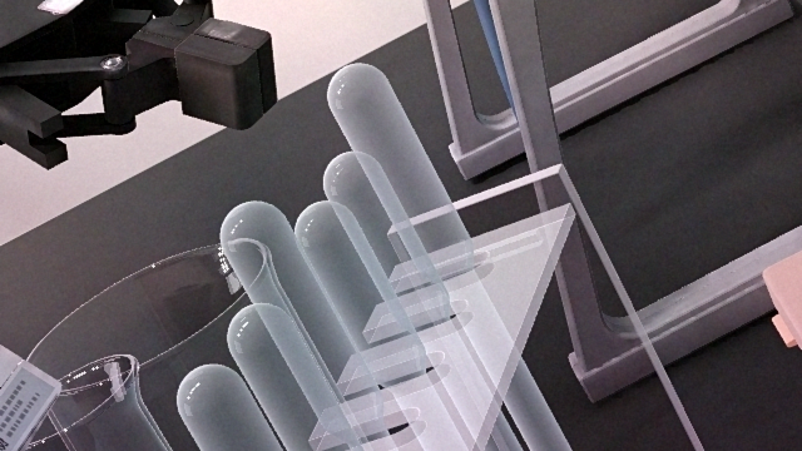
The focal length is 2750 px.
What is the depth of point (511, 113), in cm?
124.0
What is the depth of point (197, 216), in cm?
139.4
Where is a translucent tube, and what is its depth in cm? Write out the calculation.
Pixel: (297, 385)
Edge pixels: (260, 403), (319, 370)
Apparent span = sqrt((319 - 260)^2 + (403 - 370)^2) = 68 px
Physical span: about 1.3 cm
Depth = focal length * physical span / apparent span = 2750 * 1.3 / 68 = 52.6 cm
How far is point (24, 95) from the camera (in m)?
0.626
